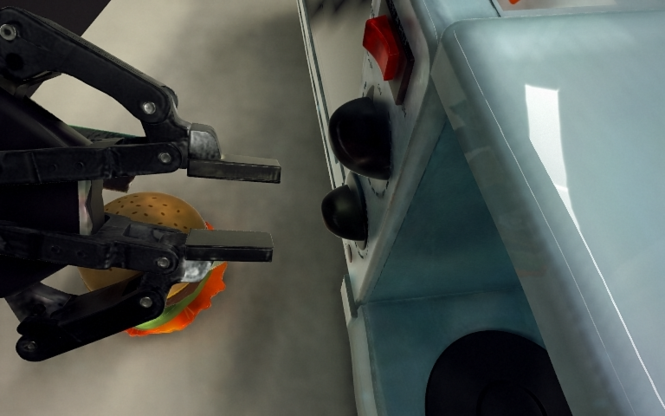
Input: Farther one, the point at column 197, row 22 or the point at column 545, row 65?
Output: the point at column 197, row 22
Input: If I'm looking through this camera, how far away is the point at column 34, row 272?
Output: approx. 6.5 inches
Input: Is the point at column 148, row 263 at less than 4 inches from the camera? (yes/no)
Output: no
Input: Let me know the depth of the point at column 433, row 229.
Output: approx. 6.2 inches
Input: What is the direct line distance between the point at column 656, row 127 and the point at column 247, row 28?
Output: approx. 15.3 inches
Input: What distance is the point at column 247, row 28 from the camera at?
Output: approx. 15.8 inches
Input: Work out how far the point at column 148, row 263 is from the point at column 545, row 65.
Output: approx. 6.1 inches
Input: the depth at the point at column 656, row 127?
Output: approx. 3.0 inches
